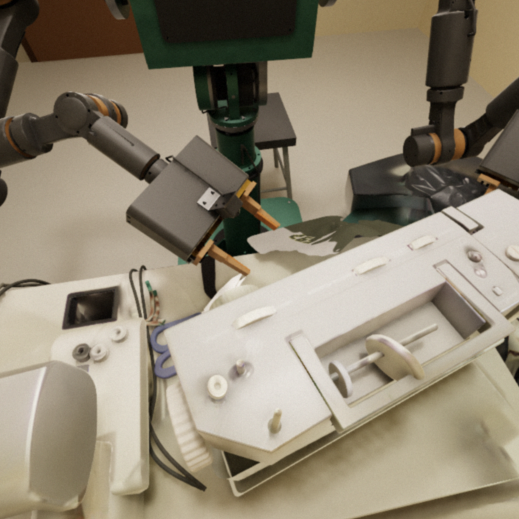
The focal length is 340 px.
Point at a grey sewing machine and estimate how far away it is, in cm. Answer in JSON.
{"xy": [246, 421], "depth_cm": 22.5}
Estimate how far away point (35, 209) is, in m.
1.744
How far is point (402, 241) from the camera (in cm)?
31.6
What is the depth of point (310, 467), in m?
0.453
